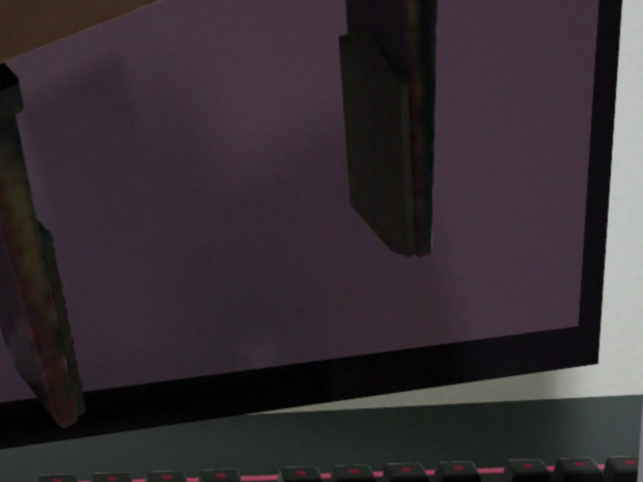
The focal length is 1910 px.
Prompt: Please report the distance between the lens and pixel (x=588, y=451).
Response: 75.7 centimeters

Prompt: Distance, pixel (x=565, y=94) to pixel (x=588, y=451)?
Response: 26.3 centimeters

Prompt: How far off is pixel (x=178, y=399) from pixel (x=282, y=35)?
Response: 9.9 centimeters

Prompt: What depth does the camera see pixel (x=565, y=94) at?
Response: 52.9 centimeters

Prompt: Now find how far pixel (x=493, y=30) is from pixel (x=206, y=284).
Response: 10.3 centimeters

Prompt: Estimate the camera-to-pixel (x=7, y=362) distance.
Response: 47.7 centimeters

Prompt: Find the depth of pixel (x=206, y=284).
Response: 49.6 centimeters

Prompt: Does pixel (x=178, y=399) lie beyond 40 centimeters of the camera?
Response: yes

